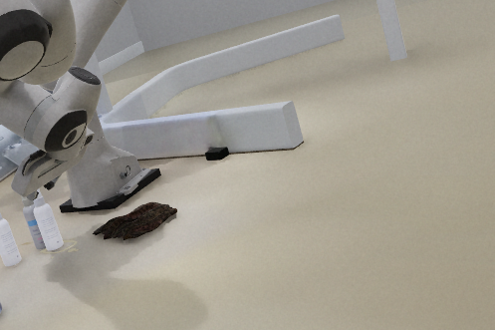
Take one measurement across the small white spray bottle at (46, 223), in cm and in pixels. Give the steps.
Physical span: about 9.6 cm
Edge pixels: (40, 206), (56, 249)
Apparent span = sqrt((56 - 40)^2 + (249 - 206)^2) = 46 px
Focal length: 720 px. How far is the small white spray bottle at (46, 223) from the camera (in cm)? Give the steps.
Depth = focal length * physical span / apparent span = 720 * 9.6 / 46 = 150.3 cm
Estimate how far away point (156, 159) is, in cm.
198.9
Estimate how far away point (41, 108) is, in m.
1.265
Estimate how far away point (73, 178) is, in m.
1.694
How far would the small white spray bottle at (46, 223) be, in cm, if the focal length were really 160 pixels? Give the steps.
Depth = focal length * physical span / apparent span = 160 * 9.6 / 46 = 33.4 cm
